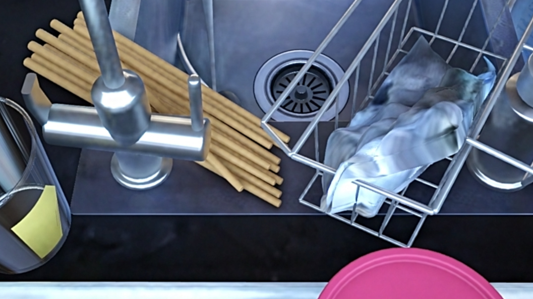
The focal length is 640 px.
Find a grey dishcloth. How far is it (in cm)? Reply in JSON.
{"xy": [400, 126], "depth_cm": 34.0}
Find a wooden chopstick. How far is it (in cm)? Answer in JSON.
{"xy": [71, 84], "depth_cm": 51.5}
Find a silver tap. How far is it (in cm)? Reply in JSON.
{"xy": [80, 127], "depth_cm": 42.5}
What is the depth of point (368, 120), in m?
0.419
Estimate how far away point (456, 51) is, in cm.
64.9
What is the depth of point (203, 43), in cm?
79.3
